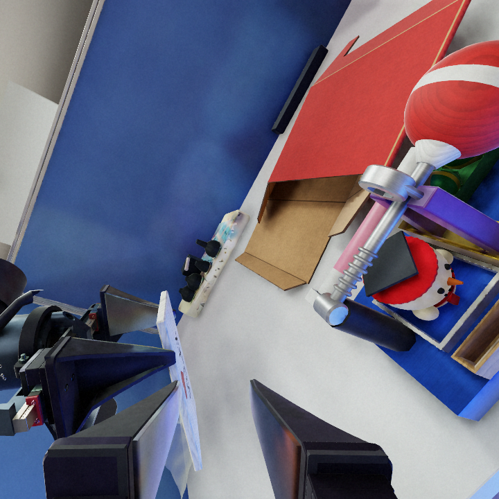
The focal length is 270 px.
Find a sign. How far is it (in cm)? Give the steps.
Position in the image: (179, 373)
Edges: (160, 299), (202, 468)
Apparent size = √((202 − 160)² + (468 − 299)²) = 174 px
Real size ≈ 13.8 cm
Distance = focal length × real size ÷ apparent size = 270 × 13.8 ÷ 174 = 21.4 cm
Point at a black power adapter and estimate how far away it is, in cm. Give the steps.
Position in the image: (195, 265)
Edges: (181, 295), (199, 258)
Apparent size = √((199 − 181)² + (295 − 258)²) = 41 px
Real size ≈ 9.8 cm
Distance = focal length × real size ÷ apparent size = 270 × 9.8 ÷ 41 = 64.5 cm
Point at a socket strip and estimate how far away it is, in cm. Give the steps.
Position in the image: (226, 239)
Edges: (185, 314), (240, 210)
Apparent size = √((240 − 185)² + (314 − 210)²) = 118 px
Real size ≈ 27.6 cm
Distance = focal length × real size ÷ apparent size = 270 × 27.6 ÷ 118 = 63.2 cm
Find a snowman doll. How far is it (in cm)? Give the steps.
Position in the image: (431, 274)
Edges: (402, 309), (428, 244)
Apparent size = √((428 − 402)² + (309 − 244)²) = 70 px
Real size ≈ 4.7 cm
Distance = focal length × real size ÷ apparent size = 270 × 4.7 ÷ 70 = 18.1 cm
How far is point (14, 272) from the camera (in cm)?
26.6
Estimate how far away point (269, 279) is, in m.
0.41
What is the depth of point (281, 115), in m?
0.61
